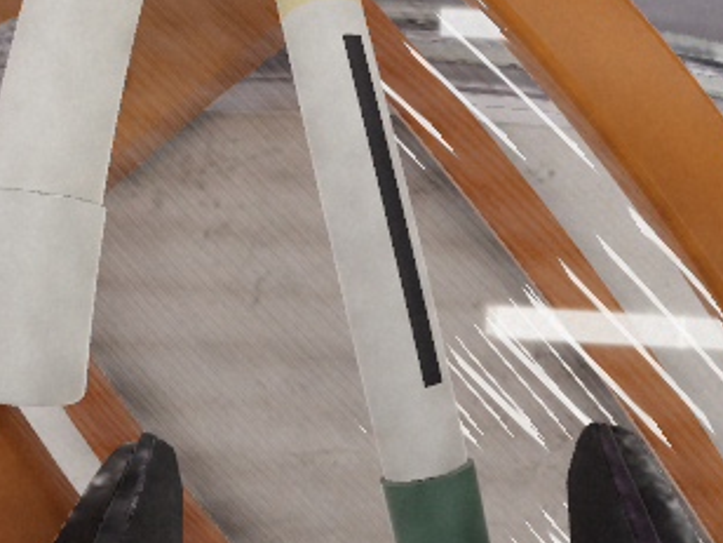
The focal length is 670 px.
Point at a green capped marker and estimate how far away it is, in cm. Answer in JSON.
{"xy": [426, 393], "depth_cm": 8.8}
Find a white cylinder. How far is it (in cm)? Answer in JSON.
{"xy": [57, 76], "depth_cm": 8.3}
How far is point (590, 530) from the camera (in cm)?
7.7
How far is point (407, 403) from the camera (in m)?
0.088
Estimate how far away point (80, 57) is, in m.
0.084
